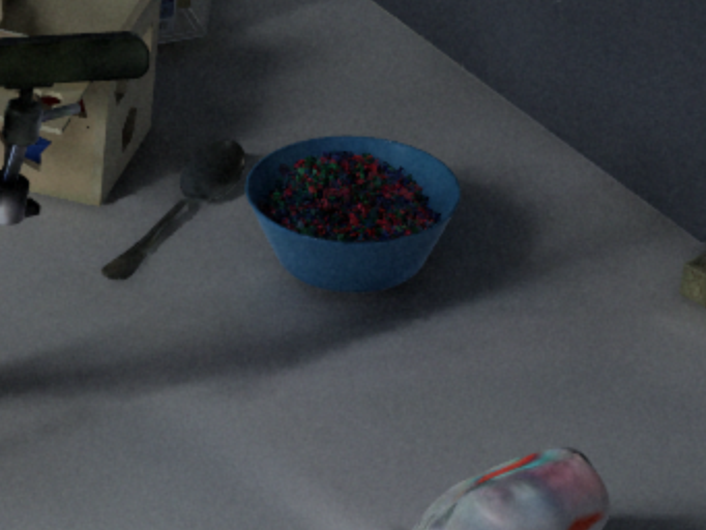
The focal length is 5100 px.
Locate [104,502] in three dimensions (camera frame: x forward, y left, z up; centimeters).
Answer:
(385.8, 18.7, -17.9)

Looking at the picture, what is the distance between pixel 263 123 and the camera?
4358 mm

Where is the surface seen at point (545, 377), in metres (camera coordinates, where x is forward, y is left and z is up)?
(4.059, -0.153, -0.090)

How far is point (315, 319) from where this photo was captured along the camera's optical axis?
4101 millimetres

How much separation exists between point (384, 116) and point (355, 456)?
1.720ft

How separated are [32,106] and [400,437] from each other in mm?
457

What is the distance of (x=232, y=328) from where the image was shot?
4079 mm

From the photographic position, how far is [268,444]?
3.944 metres

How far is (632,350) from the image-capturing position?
4.105m

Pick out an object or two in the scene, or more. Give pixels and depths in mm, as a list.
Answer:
- blue bowl [377,270]: 4101 mm
- metal spoon [212,183]: 4256 mm

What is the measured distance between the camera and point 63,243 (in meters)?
4.164

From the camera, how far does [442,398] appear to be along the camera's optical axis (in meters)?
4.020

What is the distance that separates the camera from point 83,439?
3.926m
